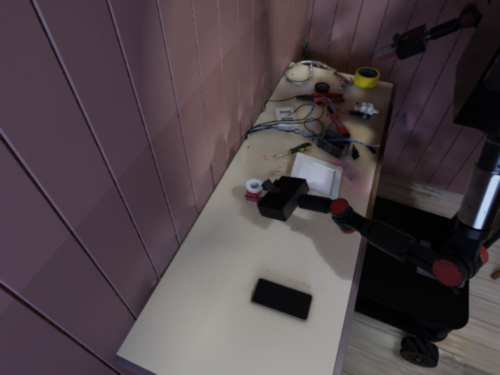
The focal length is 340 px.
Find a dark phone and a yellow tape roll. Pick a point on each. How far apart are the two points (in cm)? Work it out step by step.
Dark phone: at (293, 304), depth ≈ 86.6 cm
Yellow tape roll: at (369, 78), depth ≈ 146.0 cm
Difference in the image plane ≈ 87.4 cm
Depth difference = 146.0 - 86.6 = 59.4 cm
Straight-line distance = √(difference in the image plane² + depth difference²) = √(87.4² + 59.4²) = 105.7 cm
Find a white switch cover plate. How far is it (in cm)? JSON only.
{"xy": [276, 113], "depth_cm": 136.5}
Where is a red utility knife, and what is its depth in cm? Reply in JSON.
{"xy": [338, 122], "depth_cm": 132.3}
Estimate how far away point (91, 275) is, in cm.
61.7
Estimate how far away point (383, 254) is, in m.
1.507
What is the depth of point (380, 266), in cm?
146.8
